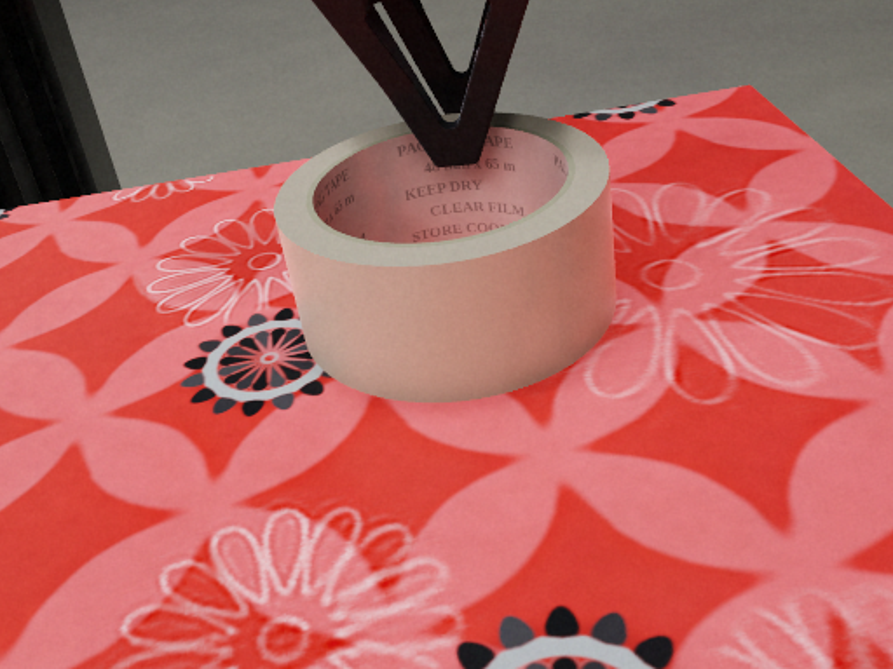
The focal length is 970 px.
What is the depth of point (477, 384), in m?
0.269
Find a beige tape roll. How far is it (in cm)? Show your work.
Location: (405, 300)
Edge pixels: (289, 277), (613, 241)
Apparent size = sqrt((613 - 289)^2 + (277 - 241)^2) = 326 px
Real size: about 9.3 cm
Depth = focal length * real size / apparent size = 970 * 9.3 / 326 = 27.7 cm
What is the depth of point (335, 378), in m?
0.289
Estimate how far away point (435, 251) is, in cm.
25.5
